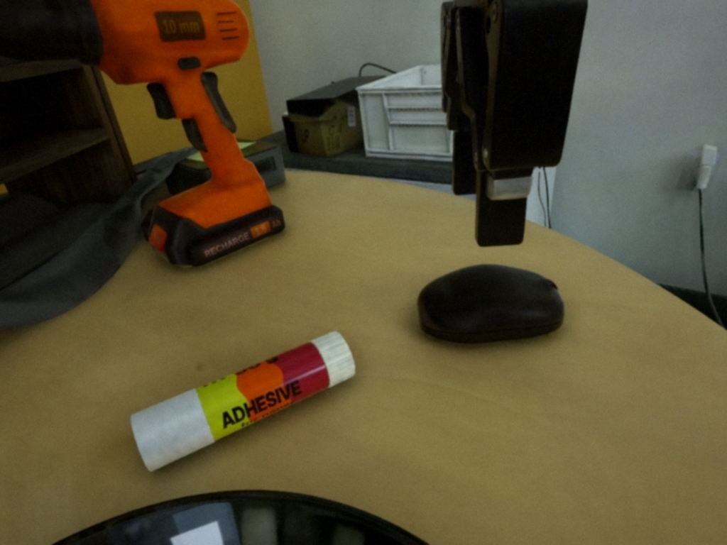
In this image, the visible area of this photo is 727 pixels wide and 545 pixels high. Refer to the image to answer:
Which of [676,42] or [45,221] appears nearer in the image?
[45,221]

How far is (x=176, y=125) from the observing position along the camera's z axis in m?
1.604

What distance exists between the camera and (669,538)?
17.7cm

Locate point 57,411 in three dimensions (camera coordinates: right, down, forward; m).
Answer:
(-0.180, 0.082, 0.268)

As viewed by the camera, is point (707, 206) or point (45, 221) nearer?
point (45, 221)

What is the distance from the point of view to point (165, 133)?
5.162ft

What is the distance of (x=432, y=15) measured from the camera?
1.416 m

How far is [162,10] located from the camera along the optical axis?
34.1cm

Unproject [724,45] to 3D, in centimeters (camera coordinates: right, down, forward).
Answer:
(86.6, -54.4, 108.9)

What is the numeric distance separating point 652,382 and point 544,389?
5.8cm

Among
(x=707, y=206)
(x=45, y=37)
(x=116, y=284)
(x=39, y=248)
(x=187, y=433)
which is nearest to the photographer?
(x=187, y=433)

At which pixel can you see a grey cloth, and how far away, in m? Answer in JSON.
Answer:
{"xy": [61, 249], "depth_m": 0.469}

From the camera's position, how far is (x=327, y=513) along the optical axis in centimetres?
13.7

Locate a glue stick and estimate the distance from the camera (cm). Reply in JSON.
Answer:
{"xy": [249, 405], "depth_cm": 23.1}

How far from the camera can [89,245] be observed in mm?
435

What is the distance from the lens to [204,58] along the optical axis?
376mm

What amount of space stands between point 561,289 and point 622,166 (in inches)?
47.57

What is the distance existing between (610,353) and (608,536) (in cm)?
11.8

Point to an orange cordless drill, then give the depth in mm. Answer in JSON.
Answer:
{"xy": [126, 47], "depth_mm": 331}

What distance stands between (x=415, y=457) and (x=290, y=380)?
75mm
